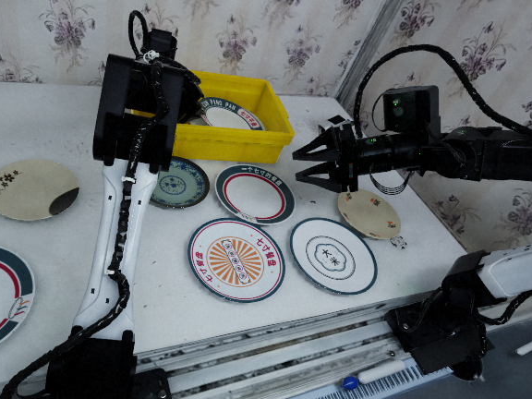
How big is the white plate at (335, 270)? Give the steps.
Actual span ≈ 18.3 cm
Opposite edges: (292, 229), (374, 283)
Span in the image = sqrt((374 - 292)^2 + (283 - 229)^2) = 98 px
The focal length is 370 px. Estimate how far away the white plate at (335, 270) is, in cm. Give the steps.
Distance from the camera = focal length * actual span / span in the image = 370 * 18.3 / 98 = 69.1 cm
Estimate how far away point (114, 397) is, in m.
0.375
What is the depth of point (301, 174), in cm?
66.6
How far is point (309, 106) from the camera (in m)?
1.166
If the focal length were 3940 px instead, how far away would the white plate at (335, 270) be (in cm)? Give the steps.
Distance from the camera = focal length * actual span / span in the image = 3940 * 18.3 / 98 = 735.7 cm
